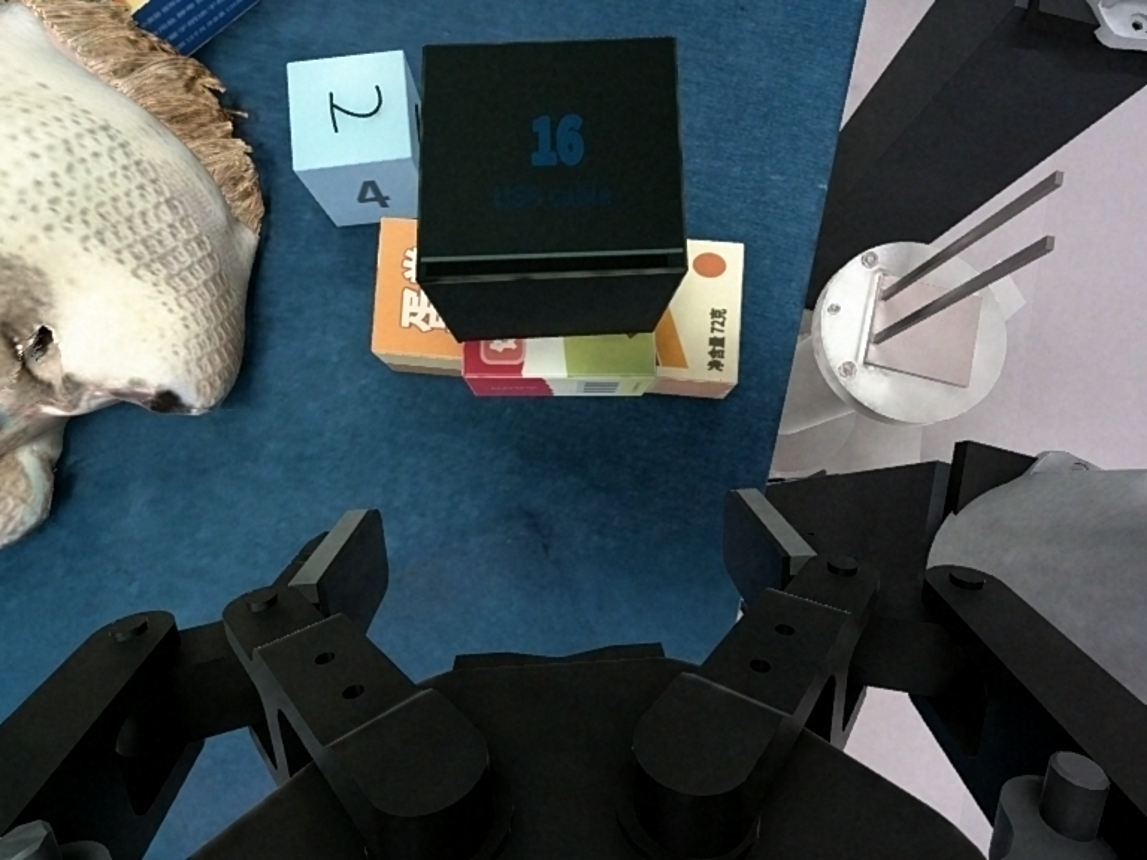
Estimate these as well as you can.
The true length of the cookie box seen at (565, 362), not its pixel size, is 10.0 centimetres.
Between the black box seen at (586, 238) and the cookie box seen at (565, 362), the one that lies farther from the camera is the cookie box.
Going straight from the cookie box seen at (565, 362) to the black box seen at (586, 238) covers 8.9 centimetres.
